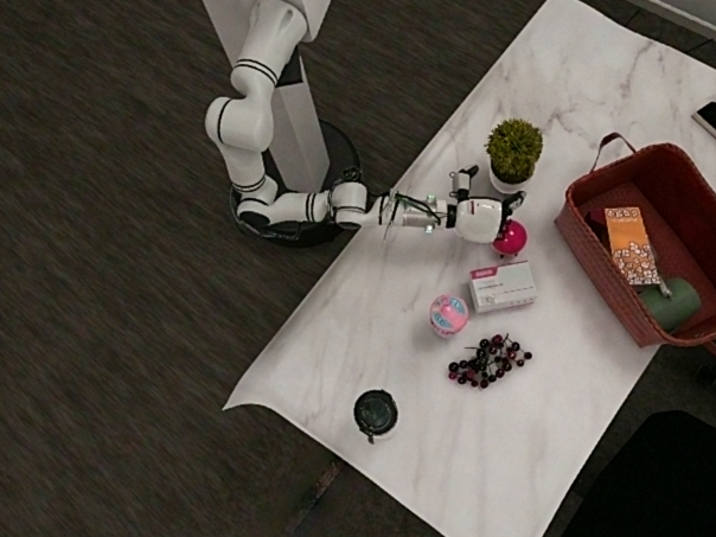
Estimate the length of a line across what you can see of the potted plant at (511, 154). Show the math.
True size ≈ 11.6 cm
Edge pixels: (483, 145), (535, 163)
Size in the image = √((535 - 483)² + (163 - 145)²) = 55 px
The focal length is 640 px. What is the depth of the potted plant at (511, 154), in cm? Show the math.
Distance from the camera = focal length · true size / size in the image = 640 · 11.6 / 55 = 135.0 cm
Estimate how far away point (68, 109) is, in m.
2.656
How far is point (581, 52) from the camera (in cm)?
157.5
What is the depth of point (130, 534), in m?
2.011
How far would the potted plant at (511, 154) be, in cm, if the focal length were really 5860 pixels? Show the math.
Distance from the camera = focal length · true size / size in the image = 5860 · 11.6 / 55 = 1235.9 cm
